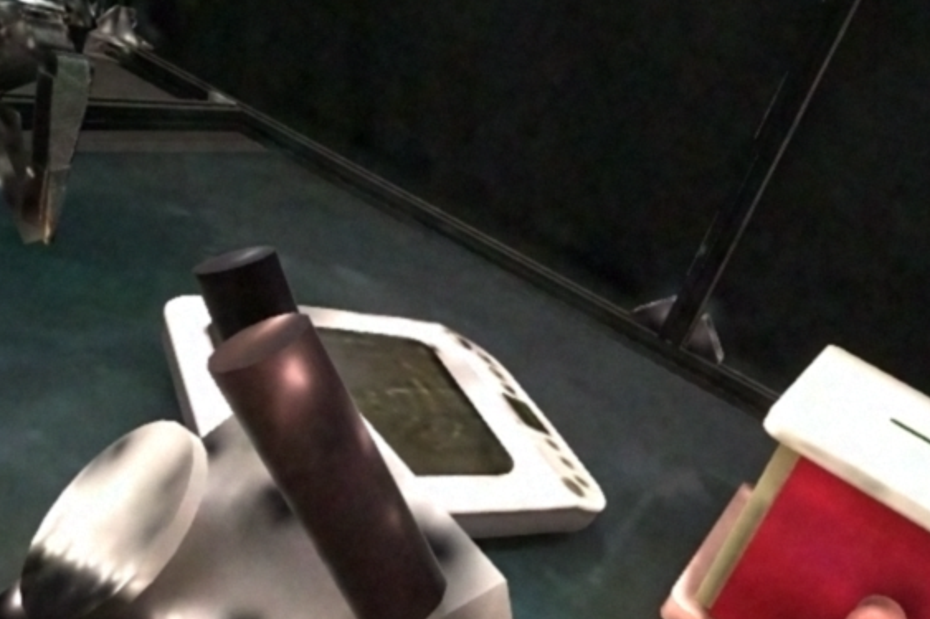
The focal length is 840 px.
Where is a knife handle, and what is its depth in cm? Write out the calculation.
Position in the image: (283, 385)
Edge pixels: (285, 501), (379, 452)
Size in pixels = √((379 − 285)² + (501 − 452)²) = 106 px
Physical size ≈ 1.6 cm
Depth = focal length × physical size / size in pixels = 840 × 1.6 / 106 = 12.7 cm
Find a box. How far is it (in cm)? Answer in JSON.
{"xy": [806, 578], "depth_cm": 33.9}
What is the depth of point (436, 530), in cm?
15.4
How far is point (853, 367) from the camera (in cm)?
43.6
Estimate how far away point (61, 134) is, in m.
0.32
